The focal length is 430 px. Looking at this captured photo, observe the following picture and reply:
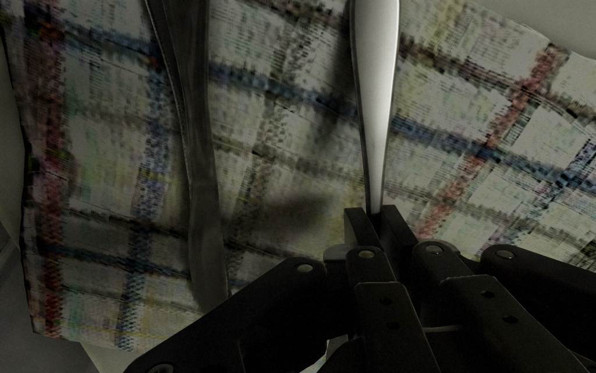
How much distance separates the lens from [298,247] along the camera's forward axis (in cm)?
21.5

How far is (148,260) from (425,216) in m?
0.139

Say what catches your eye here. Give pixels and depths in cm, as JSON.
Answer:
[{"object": "knife", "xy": [187, 50], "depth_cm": 14.3}, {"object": "spoon", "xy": [373, 91], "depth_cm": 14.8}]

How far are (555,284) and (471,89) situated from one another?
0.275 feet

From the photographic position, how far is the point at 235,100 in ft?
0.534

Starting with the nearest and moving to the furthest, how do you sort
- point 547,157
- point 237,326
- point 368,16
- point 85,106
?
point 237,326
point 368,16
point 85,106
point 547,157

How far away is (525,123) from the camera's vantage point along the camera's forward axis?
0.173 meters

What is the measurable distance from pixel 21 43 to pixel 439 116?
155 mm

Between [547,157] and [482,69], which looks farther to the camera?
[547,157]

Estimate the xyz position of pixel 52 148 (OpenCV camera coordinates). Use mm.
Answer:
(-99, -15, 173)

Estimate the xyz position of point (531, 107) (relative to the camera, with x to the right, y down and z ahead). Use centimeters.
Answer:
(9.2, -3.1, 16.8)

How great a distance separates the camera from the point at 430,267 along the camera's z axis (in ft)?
0.375

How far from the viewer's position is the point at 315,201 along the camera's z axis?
196 mm

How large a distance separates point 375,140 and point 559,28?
7.7 cm

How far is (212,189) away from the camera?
0.585 ft

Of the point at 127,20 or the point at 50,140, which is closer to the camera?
the point at 127,20

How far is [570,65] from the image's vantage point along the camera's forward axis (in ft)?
0.516

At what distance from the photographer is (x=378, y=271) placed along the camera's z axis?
0.113 m
